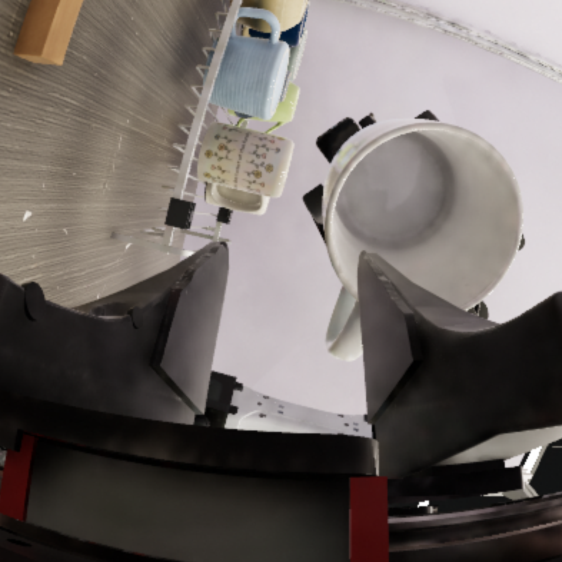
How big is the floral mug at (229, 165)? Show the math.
Physical size ≈ 12.1 cm
Opposite edges: (198, 158), (285, 180)
Apparent size = √((285 − 198)² + (180 − 158)²) = 90 px
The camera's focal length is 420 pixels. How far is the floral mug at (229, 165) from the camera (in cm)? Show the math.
Distance from the camera = focal length × physical size / apparent size = 420 × 12.1 / 90 = 56.5 cm
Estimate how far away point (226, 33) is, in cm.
41.6
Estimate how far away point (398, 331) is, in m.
0.09
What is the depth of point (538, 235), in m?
0.85
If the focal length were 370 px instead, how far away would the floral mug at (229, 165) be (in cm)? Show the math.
Distance from the camera = focal length × physical size / apparent size = 370 × 12.1 / 90 = 49.7 cm
